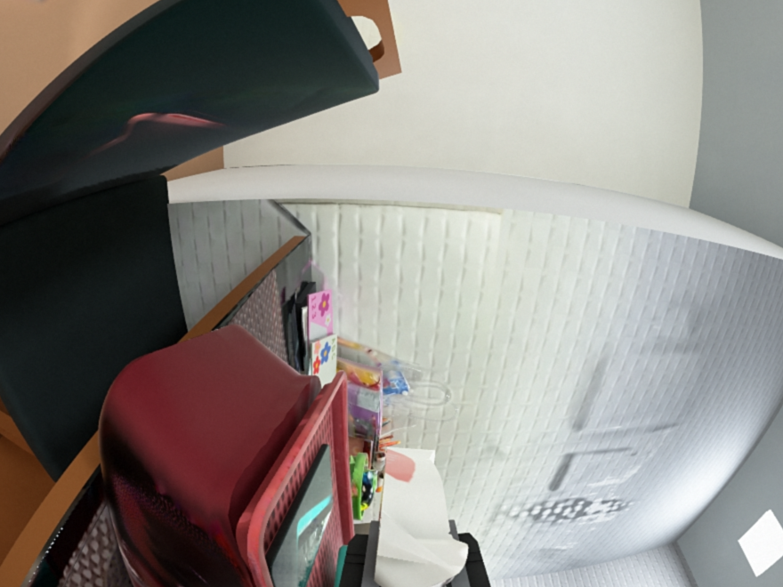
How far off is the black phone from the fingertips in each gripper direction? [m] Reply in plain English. Reaching the black phone means the fingers travel 0.074 m left, 0.086 m down and 0.066 m forward.
